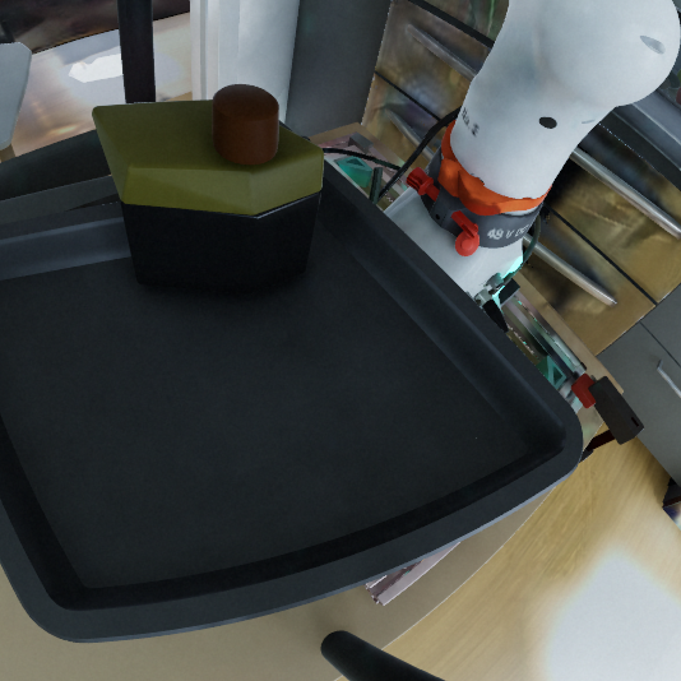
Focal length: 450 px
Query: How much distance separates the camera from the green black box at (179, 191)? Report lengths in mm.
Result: Around 232 mm
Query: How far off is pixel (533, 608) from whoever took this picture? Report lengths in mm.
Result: Around 1090 mm
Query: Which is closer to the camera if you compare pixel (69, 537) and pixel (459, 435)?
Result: Pixel (69, 537)
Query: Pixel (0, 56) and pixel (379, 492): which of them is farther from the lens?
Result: Pixel (0, 56)
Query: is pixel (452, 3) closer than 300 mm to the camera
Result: No
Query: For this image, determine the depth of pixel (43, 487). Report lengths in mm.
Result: Around 230 mm
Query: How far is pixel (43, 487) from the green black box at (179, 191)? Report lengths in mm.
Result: Around 204 mm
